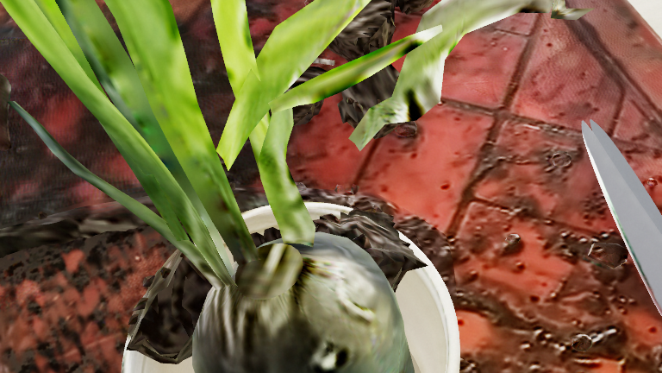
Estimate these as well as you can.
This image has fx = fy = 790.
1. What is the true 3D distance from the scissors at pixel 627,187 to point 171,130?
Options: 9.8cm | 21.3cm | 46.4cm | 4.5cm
21.3cm
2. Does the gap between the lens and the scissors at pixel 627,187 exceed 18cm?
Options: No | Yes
Yes
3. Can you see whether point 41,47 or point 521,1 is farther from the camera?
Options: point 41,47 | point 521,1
point 521,1
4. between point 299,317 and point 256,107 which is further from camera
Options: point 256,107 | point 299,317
point 299,317
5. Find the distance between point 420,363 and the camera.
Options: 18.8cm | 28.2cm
28.2cm
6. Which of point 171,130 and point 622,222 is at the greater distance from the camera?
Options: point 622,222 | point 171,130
point 622,222
